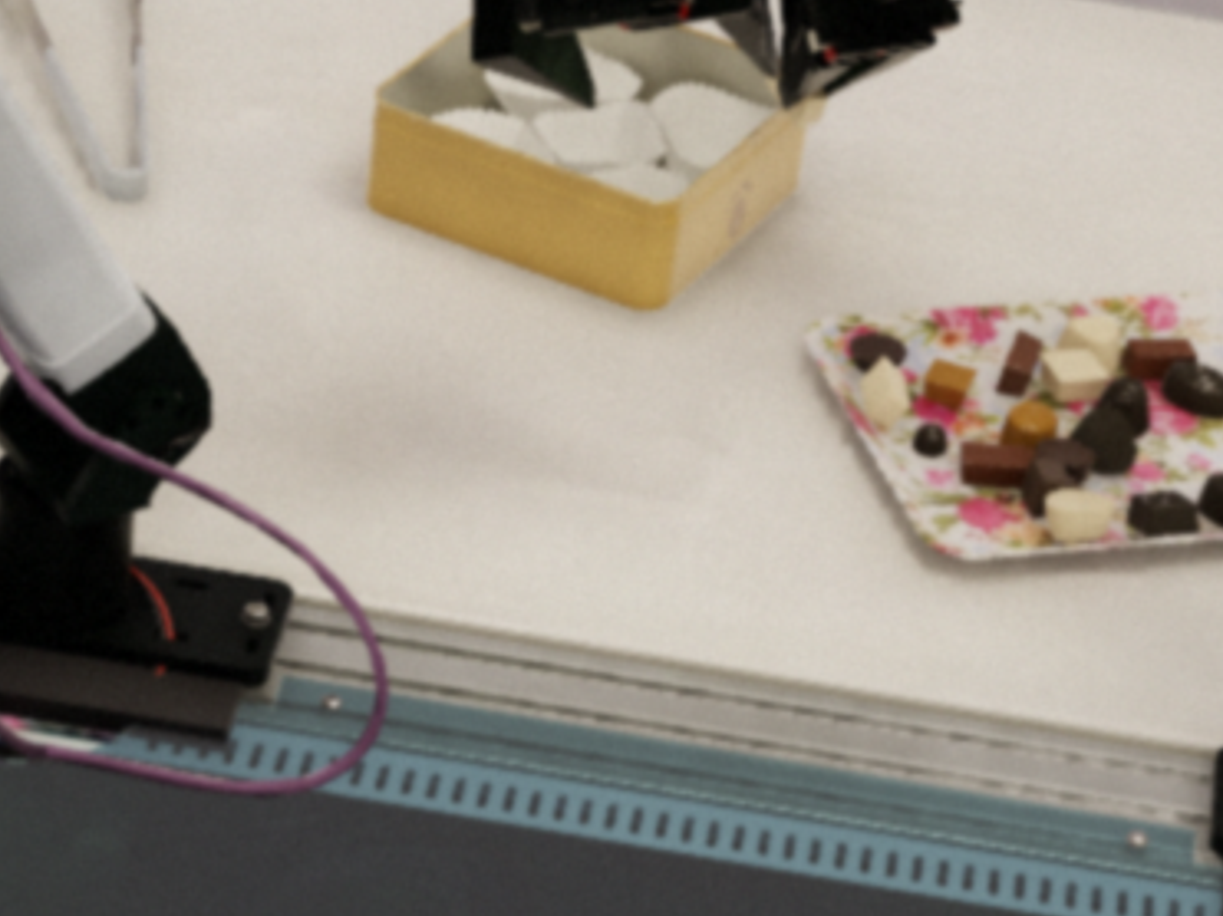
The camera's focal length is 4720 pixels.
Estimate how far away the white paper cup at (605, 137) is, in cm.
250.6
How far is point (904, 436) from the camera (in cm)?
227.4
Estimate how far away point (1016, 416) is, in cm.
226.0
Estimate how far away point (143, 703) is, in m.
2.024
